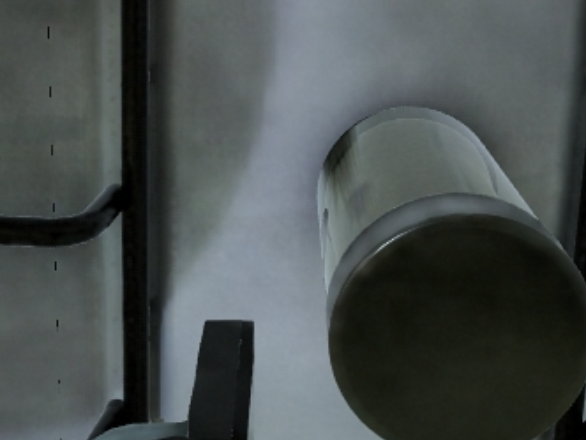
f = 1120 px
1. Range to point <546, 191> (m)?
0.274 meters
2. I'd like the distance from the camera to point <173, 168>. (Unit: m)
0.273 meters
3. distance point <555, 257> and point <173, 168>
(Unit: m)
0.117 meters
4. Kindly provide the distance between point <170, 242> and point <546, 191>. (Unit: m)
0.093 meters
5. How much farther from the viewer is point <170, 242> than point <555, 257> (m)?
0.097 meters
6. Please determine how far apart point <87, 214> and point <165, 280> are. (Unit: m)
0.036 meters
